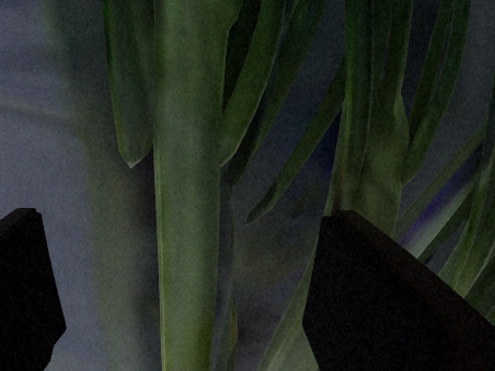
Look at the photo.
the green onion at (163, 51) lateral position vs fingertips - left 8 millimeters
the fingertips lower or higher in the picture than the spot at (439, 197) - lower
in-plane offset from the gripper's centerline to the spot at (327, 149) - right 69 millimeters / up 7 millimeters
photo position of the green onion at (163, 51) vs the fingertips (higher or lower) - higher
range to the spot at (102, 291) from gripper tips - 123 millimeters
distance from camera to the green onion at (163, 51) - 110 millimeters
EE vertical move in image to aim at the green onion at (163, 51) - up
